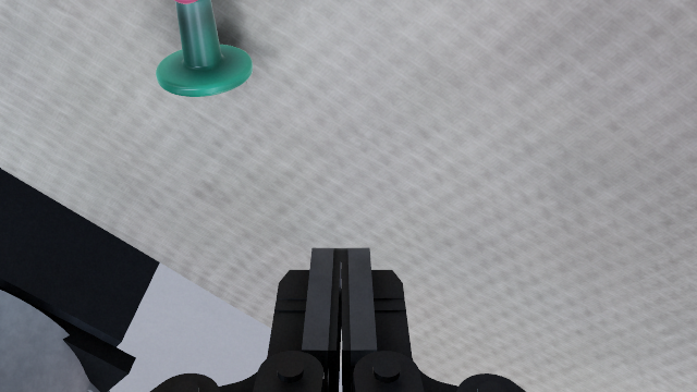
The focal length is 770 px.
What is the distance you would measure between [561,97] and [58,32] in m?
0.207

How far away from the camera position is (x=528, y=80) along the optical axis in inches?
11.41

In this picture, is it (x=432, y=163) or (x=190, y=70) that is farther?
(x=432, y=163)

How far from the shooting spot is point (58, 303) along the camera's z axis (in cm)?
48.6

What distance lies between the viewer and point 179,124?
34.4cm

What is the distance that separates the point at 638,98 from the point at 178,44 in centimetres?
18.1

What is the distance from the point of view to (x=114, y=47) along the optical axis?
1.047 feet

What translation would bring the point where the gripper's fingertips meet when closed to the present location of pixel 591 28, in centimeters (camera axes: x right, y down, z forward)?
(8.7, -8.2, 9.3)

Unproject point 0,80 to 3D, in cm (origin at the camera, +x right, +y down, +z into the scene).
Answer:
(-15.8, -5.2, 34.6)

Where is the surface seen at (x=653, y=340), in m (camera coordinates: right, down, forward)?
(0.154, 0.073, 0.385)

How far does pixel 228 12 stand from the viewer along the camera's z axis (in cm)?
29.5

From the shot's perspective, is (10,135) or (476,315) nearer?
(10,135)

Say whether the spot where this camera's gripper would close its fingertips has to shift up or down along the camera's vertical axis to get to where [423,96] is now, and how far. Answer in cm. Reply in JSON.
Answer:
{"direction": "up", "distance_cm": 6.3}

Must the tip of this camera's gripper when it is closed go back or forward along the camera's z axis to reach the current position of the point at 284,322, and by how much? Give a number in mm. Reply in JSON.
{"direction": "back", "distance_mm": 18}

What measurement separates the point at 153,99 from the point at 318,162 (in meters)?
0.078

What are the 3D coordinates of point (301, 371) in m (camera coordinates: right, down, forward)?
(-0.008, 0.031, 0.136)

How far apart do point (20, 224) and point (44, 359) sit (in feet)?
0.292

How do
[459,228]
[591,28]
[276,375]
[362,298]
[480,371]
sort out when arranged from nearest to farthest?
[276,375] < [362,298] < [591,28] < [459,228] < [480,371]

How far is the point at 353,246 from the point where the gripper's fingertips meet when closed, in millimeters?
204

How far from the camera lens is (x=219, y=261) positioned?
16.19 inches

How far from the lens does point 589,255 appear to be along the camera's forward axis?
1.150 ft

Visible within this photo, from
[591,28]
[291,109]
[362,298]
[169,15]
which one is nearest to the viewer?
[362,298]

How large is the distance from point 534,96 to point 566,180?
4.6 cm

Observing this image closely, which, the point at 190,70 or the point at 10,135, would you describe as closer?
the point at 190,70

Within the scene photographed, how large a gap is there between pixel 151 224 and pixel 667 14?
26.5 cm

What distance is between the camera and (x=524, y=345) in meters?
0.410

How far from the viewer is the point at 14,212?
19.62 inches
